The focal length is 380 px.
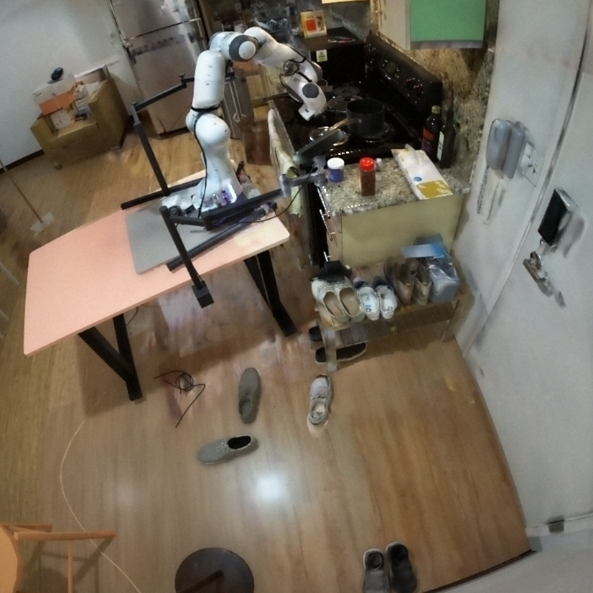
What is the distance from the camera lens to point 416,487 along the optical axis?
1.549m

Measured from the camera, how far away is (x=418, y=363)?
75.39 inches

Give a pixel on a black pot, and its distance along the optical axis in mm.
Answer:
(360,115), 1508 mm

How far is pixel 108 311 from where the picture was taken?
52.61 inches

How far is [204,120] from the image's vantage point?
4.105ft

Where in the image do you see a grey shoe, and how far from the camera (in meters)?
(371,554), 1.300 meters

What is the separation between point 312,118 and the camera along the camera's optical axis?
1759mm

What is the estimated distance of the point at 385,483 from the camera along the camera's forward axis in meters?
1.580

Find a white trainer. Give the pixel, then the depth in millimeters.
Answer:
(362, 292), 1641 millimeters

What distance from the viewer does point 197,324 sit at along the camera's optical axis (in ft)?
7.269

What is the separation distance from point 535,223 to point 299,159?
0.800 m

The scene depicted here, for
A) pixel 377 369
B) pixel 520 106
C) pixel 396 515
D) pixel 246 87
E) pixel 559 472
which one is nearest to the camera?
pixel 520 106

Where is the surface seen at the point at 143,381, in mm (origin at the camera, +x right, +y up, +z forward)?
(-870, -492, 2018)

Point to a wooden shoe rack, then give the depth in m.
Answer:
[407, 321], 1.819 m

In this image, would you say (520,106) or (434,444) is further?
(434,444)

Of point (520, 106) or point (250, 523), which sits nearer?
point (520, 106)

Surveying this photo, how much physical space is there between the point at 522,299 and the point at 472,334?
21.01 inches

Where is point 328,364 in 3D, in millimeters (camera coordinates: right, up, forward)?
(160, -336, 1869)

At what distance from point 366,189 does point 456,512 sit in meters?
1.470

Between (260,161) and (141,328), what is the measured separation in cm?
172.0

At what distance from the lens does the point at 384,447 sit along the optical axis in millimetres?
1683
